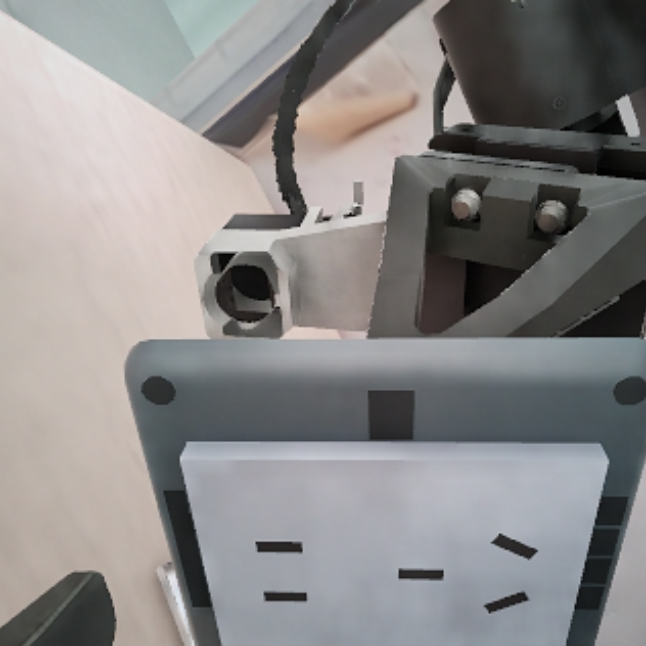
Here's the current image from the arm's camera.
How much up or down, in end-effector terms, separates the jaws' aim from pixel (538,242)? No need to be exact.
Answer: 3 centimetres up
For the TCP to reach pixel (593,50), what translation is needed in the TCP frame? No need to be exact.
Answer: 7 centimetres to the right / 7 centimetres up / 17 centimetres forward
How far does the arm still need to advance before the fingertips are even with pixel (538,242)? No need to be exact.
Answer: 7 centimetres
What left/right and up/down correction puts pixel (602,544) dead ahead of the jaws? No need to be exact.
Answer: 4 centimetres to the right / 0 centimetres up
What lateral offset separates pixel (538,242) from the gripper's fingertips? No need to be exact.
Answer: 3 centimetres to the right
